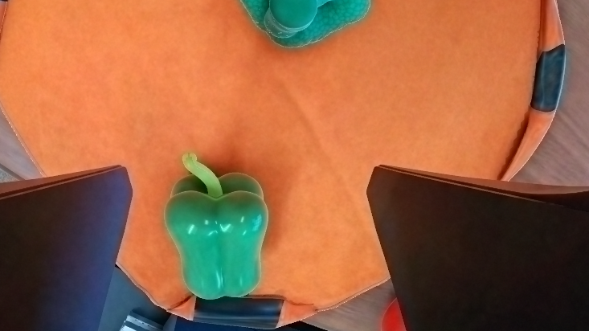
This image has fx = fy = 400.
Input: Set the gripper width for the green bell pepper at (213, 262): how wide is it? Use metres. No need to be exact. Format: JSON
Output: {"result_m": 0.04}
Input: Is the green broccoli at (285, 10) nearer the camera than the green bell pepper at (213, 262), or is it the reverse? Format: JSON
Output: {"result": "green broccoli"}
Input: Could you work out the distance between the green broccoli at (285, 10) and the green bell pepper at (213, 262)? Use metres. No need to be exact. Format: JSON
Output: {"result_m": 0.11}
